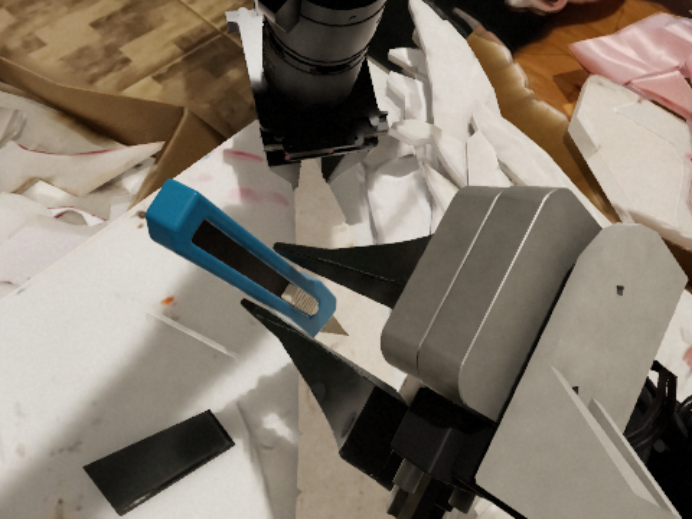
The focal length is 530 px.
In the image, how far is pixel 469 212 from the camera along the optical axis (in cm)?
9.9

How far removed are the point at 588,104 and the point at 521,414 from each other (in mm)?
494

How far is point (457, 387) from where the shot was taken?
8.2 cm

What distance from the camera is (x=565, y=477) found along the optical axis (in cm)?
7.2

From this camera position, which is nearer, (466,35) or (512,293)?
(512,293)

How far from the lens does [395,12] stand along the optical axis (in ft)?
1.913

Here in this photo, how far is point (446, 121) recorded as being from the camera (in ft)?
1.357

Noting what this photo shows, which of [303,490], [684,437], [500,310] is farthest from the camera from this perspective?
[303,490]

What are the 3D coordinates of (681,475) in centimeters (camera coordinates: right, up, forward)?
(9.9, -6.4, 14.9)

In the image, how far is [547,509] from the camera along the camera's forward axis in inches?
2.82

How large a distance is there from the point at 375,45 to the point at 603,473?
58.2cm

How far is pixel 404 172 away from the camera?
0.408 meters

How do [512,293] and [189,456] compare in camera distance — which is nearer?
[512,293]

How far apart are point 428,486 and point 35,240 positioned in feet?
2.278

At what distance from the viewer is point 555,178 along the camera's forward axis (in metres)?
0.395

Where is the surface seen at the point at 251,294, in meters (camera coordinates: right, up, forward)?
(-0.038, -0.014, 0.217)

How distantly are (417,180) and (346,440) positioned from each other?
292 millimetres
